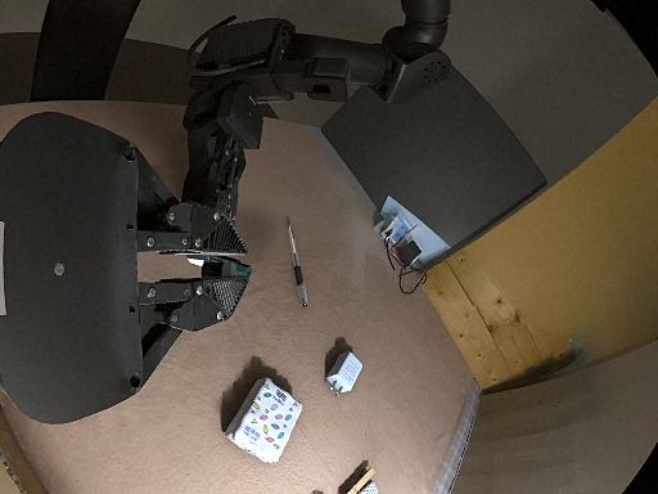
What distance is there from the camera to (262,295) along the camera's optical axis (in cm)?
36.7

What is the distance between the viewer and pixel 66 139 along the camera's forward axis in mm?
44

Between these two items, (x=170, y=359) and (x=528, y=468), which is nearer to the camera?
(x=170, y=359)

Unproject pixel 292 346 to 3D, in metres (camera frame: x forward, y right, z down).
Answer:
(0.352, -0.047, 0.129)

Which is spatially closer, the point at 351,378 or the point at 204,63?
the point at 204,63

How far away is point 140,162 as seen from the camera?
94 mm

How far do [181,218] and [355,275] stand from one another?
17.23 inches

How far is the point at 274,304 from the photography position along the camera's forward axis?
1.219 feet

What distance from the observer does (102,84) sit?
0.320 meters

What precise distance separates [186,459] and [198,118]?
321 millimetres

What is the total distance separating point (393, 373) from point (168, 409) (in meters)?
0.365

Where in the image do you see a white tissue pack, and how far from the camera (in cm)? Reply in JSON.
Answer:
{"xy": [266, 407], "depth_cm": 25.5}

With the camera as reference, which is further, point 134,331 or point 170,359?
point 170,359

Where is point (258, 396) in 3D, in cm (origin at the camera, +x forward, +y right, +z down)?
(25.7, -7.1, 15.2)

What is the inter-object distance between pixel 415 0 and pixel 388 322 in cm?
56.4

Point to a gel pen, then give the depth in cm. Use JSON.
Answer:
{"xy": [289, 224], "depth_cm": 47.0}

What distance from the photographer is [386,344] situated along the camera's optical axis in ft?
1.588

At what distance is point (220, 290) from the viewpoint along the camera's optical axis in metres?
0.152

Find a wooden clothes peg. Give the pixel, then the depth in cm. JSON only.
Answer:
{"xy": [365, 475], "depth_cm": 28.3}

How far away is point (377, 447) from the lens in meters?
0.339

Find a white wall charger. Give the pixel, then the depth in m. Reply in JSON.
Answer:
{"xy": [342, 376], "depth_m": 0.347}
